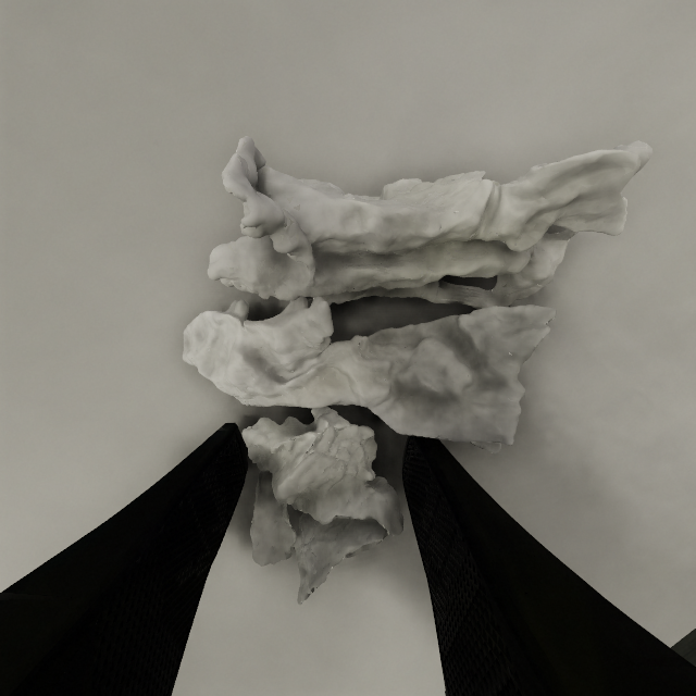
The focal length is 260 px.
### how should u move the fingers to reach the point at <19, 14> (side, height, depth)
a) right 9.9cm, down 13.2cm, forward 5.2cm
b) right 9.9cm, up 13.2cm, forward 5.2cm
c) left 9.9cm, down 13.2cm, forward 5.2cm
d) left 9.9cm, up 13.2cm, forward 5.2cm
d

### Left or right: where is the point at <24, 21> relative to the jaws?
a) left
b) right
a

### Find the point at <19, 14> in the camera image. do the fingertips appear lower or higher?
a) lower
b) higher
a

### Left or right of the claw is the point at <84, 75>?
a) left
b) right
a

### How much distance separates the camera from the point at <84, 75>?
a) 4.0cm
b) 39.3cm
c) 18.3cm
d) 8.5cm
d

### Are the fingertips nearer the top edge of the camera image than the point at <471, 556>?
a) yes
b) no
a

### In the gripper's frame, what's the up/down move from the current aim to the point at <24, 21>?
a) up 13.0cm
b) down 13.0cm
a

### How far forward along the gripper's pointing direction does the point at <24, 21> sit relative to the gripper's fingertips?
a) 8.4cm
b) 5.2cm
b

